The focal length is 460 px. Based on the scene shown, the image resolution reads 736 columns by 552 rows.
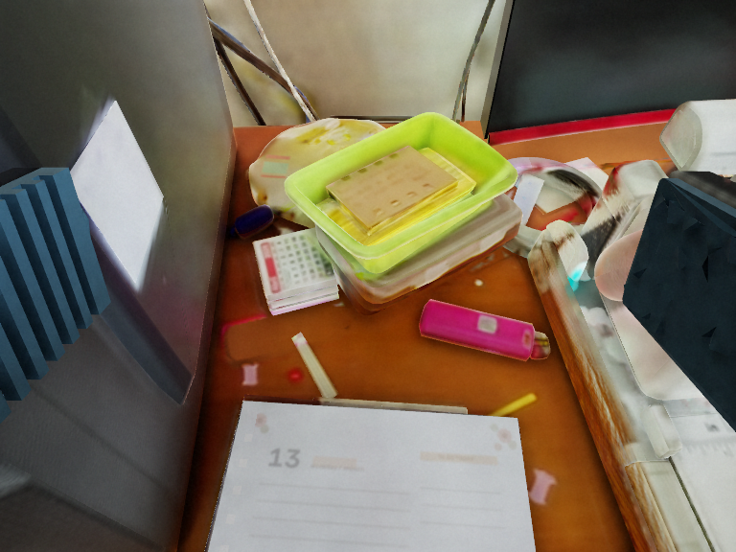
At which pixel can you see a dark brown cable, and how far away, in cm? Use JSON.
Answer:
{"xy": [230, 71], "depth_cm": 41.7}

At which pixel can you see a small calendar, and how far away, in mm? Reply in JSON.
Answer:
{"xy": [298, 265], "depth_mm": 306}

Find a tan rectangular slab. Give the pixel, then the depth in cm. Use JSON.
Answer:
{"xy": [419, 185], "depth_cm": 28.9}

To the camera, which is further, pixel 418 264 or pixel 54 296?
pixel 418 264

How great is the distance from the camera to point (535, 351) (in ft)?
0.934

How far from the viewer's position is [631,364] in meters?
0.246

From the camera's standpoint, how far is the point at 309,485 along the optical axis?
0.227 metres

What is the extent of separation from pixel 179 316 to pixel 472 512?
16.8cm

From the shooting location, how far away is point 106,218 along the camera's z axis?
154 millimetres

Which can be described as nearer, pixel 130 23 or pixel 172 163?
pixel 130 23

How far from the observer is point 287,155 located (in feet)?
1.297

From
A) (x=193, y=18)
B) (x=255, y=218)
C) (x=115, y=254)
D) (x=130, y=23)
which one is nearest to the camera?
(x=115, y=254)

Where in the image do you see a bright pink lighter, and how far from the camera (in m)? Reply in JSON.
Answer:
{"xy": [466, 333], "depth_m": 0.287}

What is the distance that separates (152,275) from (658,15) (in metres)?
0.302

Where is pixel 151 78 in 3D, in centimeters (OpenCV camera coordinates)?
(-9.5, -8.7, 20.5)

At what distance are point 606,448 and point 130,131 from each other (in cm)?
27.0

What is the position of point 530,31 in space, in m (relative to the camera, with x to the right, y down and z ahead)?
(0.090, -0.135, 0.256)

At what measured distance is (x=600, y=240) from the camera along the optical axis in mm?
277

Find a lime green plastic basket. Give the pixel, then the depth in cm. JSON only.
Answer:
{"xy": [472, 159], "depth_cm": 30.0}

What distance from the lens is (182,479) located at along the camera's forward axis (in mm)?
239

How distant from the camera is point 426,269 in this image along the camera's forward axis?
0.895 ft

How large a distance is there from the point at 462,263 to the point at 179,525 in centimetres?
21.0
